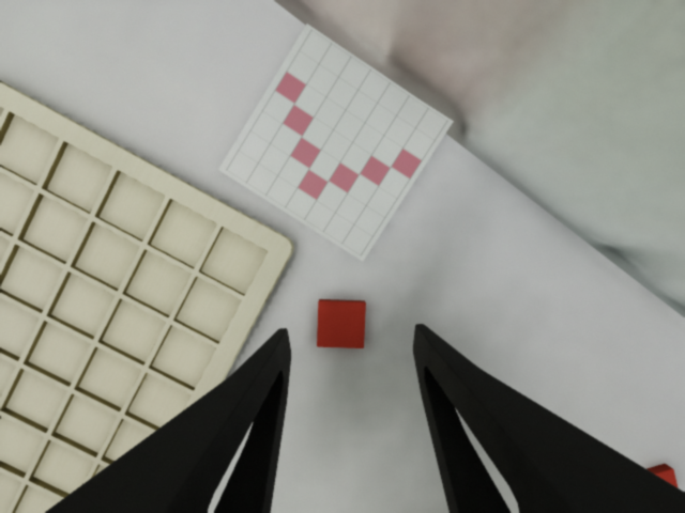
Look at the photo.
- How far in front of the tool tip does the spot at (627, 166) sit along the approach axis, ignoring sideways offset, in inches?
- 1.1 in more.
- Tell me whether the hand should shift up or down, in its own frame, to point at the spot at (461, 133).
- The gripper should go up.
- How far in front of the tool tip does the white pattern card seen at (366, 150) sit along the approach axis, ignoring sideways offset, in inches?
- 3.0 in more.
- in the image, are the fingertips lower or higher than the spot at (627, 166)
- In the image, the fingertips appear lower than the spot at (627, 166).
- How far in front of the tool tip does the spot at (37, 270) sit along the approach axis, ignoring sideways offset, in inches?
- 1.9 in more.
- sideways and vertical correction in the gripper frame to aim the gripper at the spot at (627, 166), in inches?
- You'd move 4.1 in right and 2.3 in up.
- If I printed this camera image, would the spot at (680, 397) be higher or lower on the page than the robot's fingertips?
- In the camera image, the spot at (680, 397) appears lower than the robot's fingertips.
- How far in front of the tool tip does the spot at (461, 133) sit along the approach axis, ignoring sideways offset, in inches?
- 3.7 in more.
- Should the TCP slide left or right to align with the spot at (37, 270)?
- Left, no doubt.
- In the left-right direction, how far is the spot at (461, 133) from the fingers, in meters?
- Around 0.065 m right.
